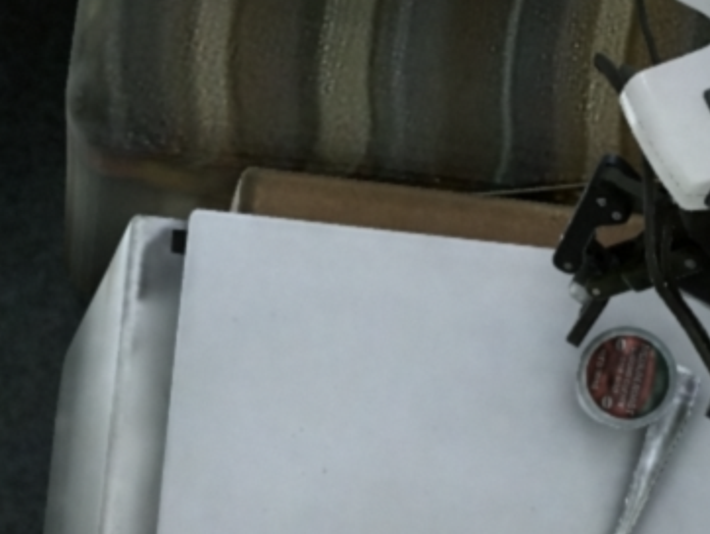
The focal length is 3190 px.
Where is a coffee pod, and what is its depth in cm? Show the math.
Location: (642, 372)
Edges: (627, 325), (627, 427)
Size in pixels = 427 - 325 = 102 px
Real size ≈ 4.9 cm
Distance = focal length * real size / size in pixels = 3190 * 4.9 / 102 = 153.2 cm
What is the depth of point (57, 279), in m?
2.242
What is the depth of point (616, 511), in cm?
157.7
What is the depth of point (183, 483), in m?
1.553
